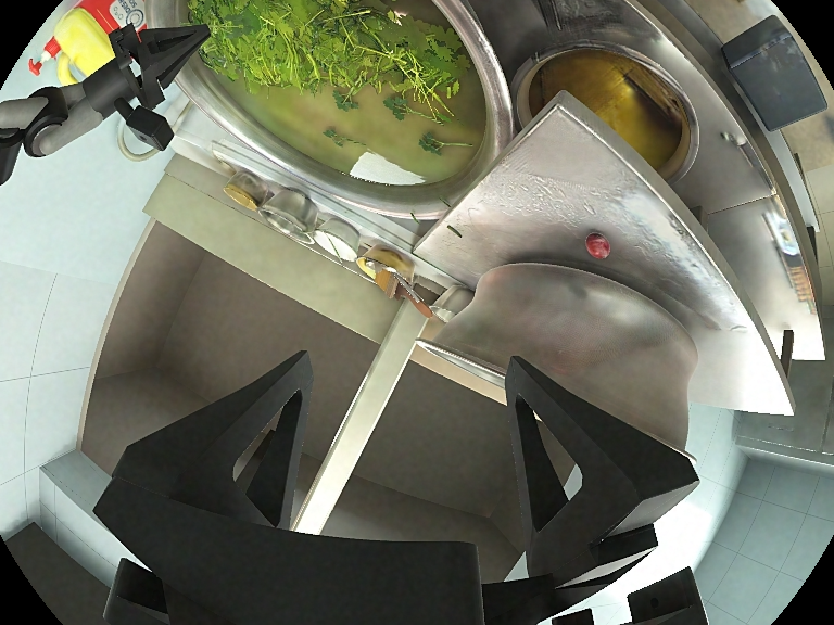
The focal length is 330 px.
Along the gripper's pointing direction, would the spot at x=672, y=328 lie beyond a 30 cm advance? no
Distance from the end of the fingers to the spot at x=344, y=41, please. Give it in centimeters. 41.0
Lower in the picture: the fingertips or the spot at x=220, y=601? the spot at x=220, y=601
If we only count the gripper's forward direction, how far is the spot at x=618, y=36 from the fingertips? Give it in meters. 0.276
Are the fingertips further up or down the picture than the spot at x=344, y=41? down
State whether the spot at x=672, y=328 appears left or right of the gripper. right
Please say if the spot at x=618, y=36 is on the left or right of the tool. right
